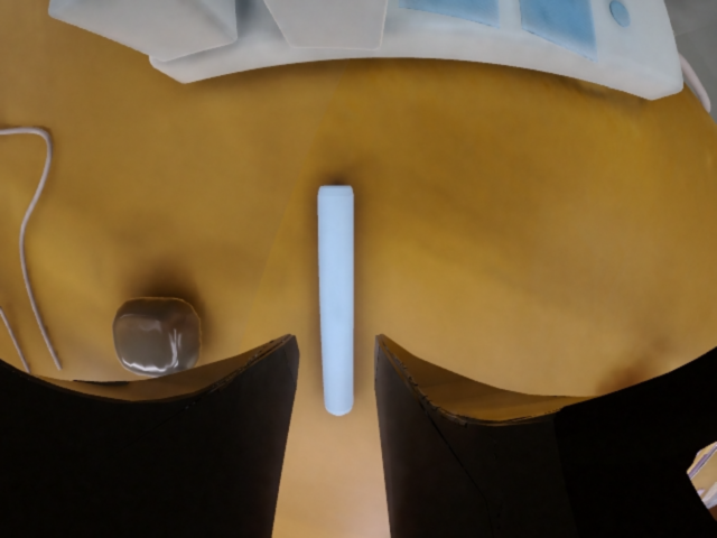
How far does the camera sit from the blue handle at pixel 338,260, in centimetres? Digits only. 12.2
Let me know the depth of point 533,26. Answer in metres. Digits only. 0.080
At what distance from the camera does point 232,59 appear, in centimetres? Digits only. 9.6
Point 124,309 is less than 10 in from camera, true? yes
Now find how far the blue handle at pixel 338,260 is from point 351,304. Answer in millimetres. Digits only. 20
